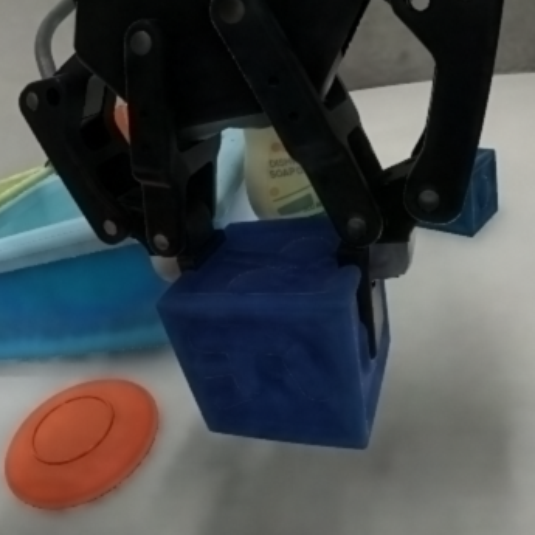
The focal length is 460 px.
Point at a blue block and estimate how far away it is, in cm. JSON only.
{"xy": [283, 307], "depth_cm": 10.7}
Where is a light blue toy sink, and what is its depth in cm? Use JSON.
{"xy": [16, 231], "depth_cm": 37.5}
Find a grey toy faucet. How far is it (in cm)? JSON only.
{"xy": [45, 36], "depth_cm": 37.5}
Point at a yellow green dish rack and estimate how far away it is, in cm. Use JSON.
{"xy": [19, 186], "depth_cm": 39.8}
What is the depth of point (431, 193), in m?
0.094
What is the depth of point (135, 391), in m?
0.245
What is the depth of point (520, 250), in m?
0.278
